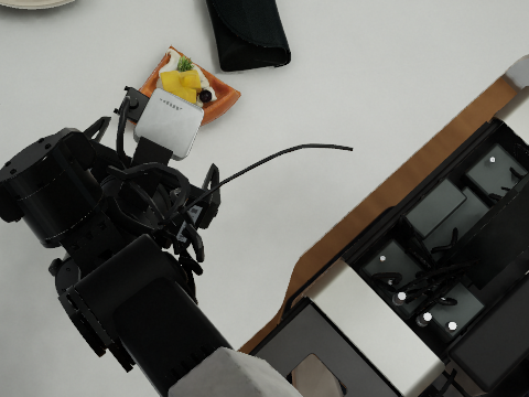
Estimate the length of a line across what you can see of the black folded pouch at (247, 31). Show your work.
Actual size ≈ 6.8 cm
Endpoints: (215, 39), (282, 24)
Size in the image = √((282 − 215)² + (39 − 24)²) = 69 px
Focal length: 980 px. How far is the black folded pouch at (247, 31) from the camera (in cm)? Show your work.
Distance = focal length × actual size ÷ size in the image = 980 × 6.8 ÷ 69 = 96.6 cm
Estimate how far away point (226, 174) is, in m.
0.958
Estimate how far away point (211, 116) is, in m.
0.940
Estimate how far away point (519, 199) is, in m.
0.794
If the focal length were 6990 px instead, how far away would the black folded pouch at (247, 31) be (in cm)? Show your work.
Distance = focal length × actual size ÷ size in the image = 6990 × 6.8 ÷ 69 = 688.9 cm
